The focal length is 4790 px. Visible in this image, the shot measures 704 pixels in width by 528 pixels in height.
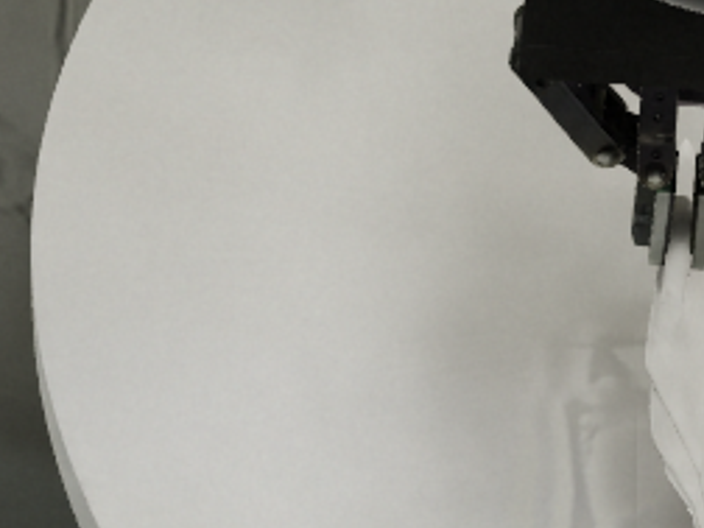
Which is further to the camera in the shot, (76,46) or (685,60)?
(76,46)

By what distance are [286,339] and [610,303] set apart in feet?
0.396

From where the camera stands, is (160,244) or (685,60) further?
(160,244)

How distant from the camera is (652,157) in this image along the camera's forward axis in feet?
5.210

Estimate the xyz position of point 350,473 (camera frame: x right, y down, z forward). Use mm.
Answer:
(0, 74, 1693)

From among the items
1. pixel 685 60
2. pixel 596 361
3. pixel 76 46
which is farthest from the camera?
pixel 76 46

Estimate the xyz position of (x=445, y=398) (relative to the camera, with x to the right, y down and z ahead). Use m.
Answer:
(0.034, 0.048, 1.722)

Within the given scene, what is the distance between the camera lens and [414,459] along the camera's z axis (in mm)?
1699

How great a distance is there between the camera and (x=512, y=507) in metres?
1.682

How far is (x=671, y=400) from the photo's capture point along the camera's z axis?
1608 millimetres

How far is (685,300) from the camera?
162.0 cm

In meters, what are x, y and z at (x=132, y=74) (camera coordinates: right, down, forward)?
(-0.085, -0.073, 1.853)

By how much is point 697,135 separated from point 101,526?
0.305 metres

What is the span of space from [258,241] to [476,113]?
112mm

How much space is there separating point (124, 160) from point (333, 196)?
0.082 metres

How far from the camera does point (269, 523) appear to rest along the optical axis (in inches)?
65.91

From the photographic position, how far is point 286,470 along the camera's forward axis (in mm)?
1694

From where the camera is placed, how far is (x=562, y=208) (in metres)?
1.799

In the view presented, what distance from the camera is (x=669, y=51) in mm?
1440

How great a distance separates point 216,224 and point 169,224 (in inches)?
0.70

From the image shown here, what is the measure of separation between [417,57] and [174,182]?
119 millimetres

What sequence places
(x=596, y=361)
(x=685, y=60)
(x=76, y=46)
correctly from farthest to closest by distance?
(x=76, y=46), (x=596, y=361), (x=685, y=60)
